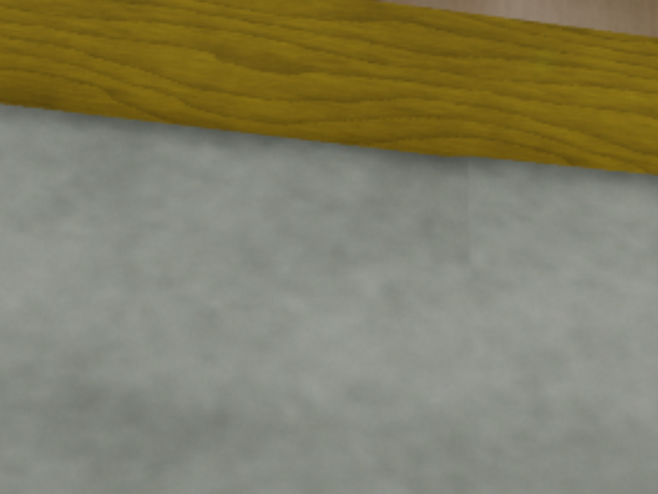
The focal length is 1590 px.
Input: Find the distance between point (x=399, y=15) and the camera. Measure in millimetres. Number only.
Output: 241
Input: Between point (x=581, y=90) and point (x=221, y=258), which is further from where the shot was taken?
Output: point (x=581, y=90)
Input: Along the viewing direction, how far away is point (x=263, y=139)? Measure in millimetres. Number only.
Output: 203
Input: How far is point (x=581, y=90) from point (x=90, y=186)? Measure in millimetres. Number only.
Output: 78
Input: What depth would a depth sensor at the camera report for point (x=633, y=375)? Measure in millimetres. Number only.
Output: 178
